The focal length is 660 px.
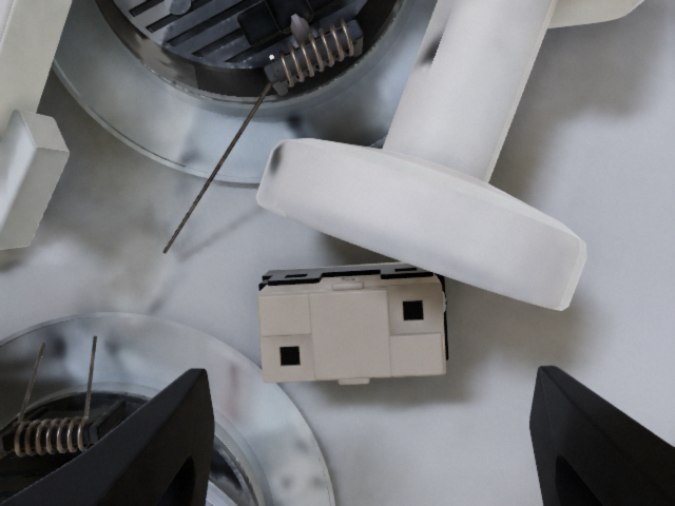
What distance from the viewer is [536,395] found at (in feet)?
0.368

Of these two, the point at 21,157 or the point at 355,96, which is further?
the point at 355,96

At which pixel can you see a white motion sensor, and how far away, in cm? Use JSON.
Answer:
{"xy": [465, 108], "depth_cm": 12.5}

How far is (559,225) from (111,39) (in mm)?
119

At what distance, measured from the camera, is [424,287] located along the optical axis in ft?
0.459

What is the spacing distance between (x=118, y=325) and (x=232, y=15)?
85 mm

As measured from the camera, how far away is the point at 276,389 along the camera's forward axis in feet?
0.571

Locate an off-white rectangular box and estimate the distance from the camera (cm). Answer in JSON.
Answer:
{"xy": [302, 337], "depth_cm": 14.3}

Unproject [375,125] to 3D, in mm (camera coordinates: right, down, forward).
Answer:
(10, -32, 168)

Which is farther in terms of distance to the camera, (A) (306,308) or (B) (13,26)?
(A) (306,308)

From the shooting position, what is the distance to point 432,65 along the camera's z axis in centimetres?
12.8

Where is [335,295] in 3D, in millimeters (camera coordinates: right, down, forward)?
(0, 9, 140)

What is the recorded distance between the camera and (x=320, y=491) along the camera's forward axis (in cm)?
17.8

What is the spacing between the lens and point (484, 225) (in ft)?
0.345

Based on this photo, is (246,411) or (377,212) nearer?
(377,212)

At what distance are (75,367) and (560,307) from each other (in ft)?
0.412

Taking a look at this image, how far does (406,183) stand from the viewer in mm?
105

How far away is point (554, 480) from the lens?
102mm
